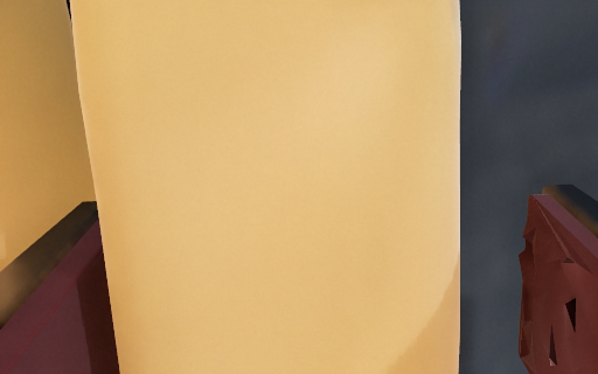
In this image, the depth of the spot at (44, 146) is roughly 71 millimeters.
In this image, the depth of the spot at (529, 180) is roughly 104 millimeters.
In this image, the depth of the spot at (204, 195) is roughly 48 millimeters.
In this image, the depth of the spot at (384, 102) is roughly 50 millimeters.
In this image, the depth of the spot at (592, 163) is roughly 105 millimeters.
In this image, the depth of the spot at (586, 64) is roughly 100 millimeters.
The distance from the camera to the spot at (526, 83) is 99 millimeters.
